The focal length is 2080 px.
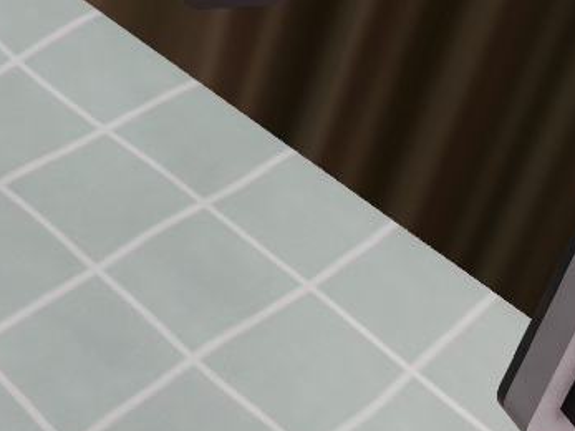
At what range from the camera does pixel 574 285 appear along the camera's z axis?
0.780ft

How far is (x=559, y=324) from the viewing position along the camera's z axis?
0.241m

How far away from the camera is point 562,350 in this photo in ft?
0.789

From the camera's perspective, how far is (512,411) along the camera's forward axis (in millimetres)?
250

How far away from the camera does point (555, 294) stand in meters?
0.240

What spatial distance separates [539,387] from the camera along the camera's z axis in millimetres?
245

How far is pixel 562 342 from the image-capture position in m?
0.240

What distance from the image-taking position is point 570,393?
0.246 meters

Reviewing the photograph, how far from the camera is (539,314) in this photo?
24.3 centimetres
